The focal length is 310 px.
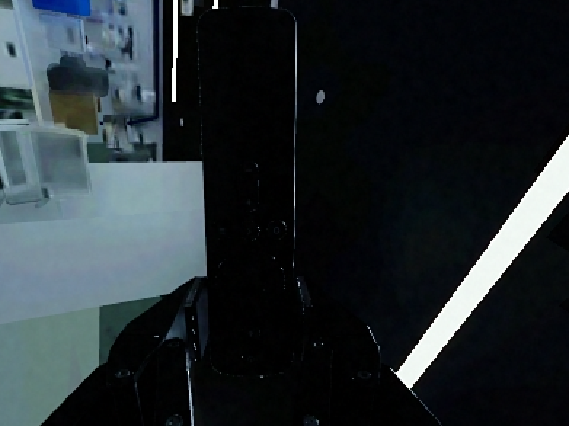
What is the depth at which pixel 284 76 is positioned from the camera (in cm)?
11.4

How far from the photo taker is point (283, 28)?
111 millimetres

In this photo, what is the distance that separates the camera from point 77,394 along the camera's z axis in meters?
0.079

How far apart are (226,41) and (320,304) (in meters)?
0.101

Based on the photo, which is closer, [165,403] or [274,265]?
[165,403]

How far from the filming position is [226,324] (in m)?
0.130

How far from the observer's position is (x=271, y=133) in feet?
0.382

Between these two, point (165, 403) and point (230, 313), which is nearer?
point (165, 403)

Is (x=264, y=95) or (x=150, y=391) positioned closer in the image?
(x=150, y=391)

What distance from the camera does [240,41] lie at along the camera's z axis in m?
0.109

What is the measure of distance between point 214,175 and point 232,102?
0.028m

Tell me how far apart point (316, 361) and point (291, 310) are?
4.6 cm

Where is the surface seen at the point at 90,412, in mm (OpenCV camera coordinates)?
(-51, 51, 76)

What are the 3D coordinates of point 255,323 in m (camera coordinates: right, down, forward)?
(-0.013, 0.046, 0.130)

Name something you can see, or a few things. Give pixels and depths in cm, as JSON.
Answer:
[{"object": "black remote control", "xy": [245, 42], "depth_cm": 10.9}]

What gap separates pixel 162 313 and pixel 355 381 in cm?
6.6

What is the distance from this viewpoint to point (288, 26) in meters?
0.112

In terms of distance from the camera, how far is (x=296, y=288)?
0.419ft
